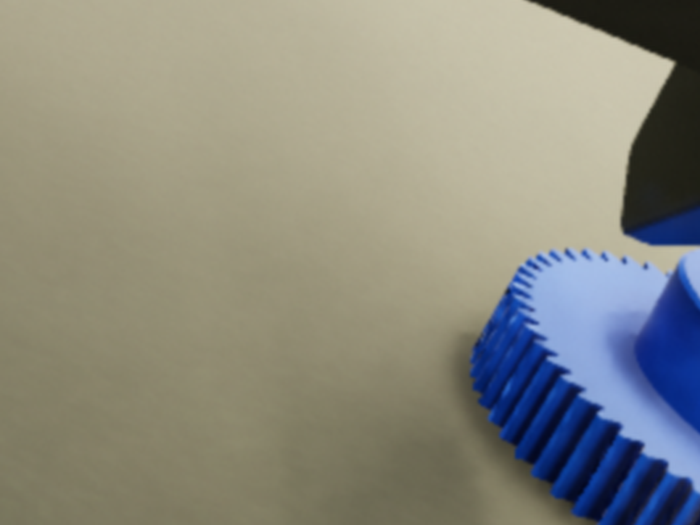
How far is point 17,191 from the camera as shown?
0.45m

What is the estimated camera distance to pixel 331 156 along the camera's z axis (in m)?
0.51

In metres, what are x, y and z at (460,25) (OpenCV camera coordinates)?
(0.014, -0.030, 0.572)

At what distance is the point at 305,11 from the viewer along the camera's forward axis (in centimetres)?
54.5

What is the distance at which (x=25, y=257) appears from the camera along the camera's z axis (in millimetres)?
437

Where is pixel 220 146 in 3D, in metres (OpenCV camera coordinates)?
(-0.014, -0.013, 0.490)

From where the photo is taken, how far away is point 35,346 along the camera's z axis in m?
0.42

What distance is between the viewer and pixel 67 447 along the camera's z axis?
404 mm

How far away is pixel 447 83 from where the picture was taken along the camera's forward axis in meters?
0.55

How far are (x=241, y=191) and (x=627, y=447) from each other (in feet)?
0.19

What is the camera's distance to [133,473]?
1.332 feet

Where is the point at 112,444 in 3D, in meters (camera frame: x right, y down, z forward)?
(-0.022, 0.017, 0.409)

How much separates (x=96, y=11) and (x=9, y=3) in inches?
0.59

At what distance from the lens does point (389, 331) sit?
18.42 inches
